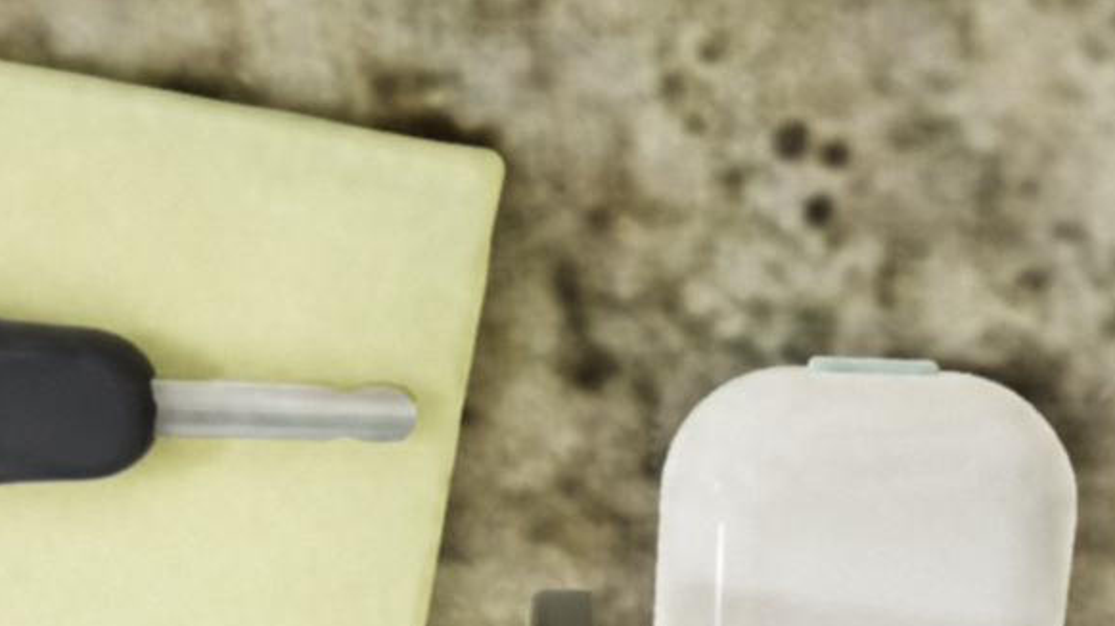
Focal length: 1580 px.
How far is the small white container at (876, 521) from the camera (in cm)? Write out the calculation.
Actual size: about 4.3 cm
Edges: (657, 571), (1066, 586)
Size in the image = sqrt((1066 - 657)^2 + (586 - 571)^2) = 409 px
Distance = focal length * actual size / size in the image = 1580 * 4.3 / 409 = 16.6 cm
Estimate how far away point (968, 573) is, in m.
0.164
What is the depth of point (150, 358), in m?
0.163
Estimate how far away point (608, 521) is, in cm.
18.7
